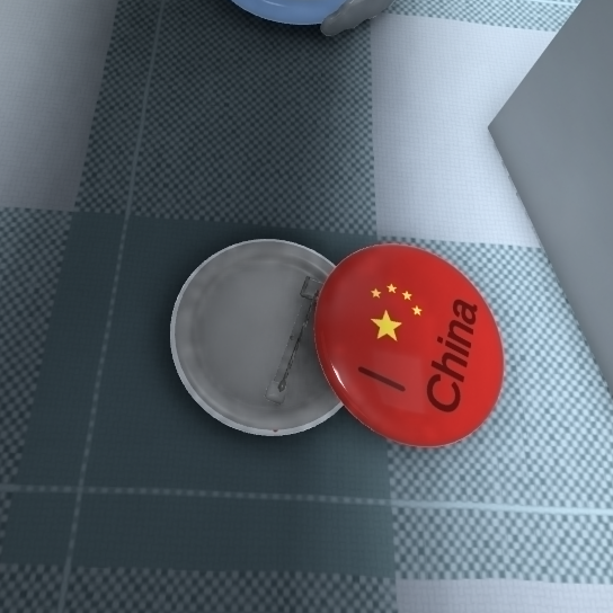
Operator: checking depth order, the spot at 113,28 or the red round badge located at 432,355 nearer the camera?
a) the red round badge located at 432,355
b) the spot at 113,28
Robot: a
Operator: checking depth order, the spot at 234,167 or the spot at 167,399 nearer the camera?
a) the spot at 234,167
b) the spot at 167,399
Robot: b
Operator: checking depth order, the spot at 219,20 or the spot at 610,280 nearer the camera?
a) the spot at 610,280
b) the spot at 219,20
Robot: a
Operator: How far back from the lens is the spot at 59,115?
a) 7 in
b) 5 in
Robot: b
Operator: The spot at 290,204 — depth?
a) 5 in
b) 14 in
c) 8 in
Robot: a
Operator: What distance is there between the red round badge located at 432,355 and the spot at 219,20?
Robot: 4 in
